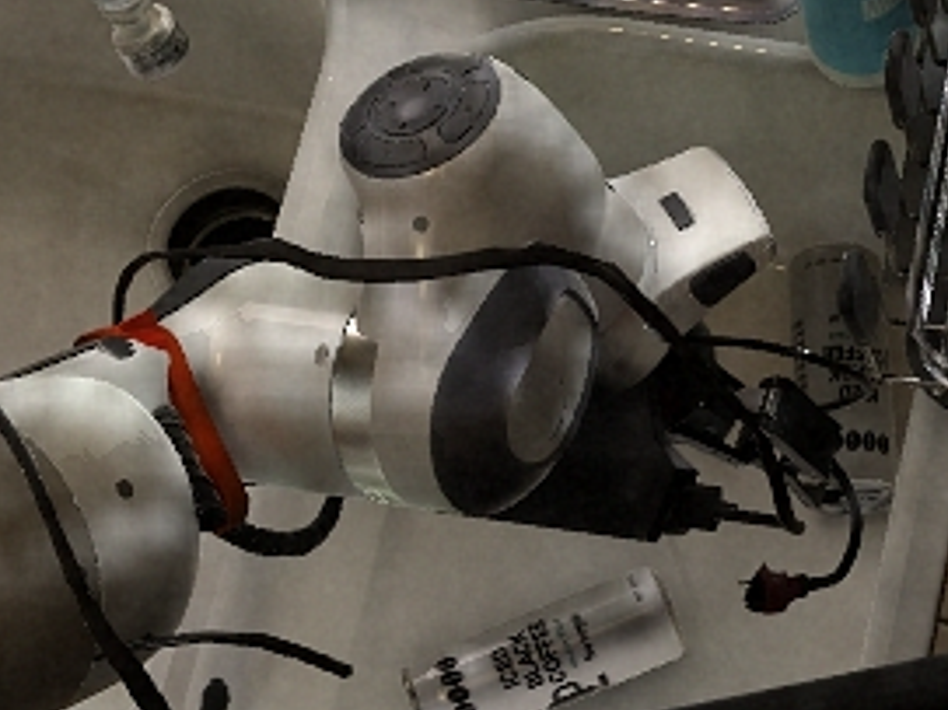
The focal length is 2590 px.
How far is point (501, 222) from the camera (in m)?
1.02
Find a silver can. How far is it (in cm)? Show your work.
Position in the image: (526, 652)
Endpoints: (524, 614), (563, 706)
Size in the image = √((563 - 524)² + (706 - 614)²) = 100 px
Real size ≈ 5.7 cm
Depth = focal length × real size / size in the image = 2590 × 5.7 / 100 = 147.6 cm
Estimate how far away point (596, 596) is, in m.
1.47
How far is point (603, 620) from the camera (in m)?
1.46
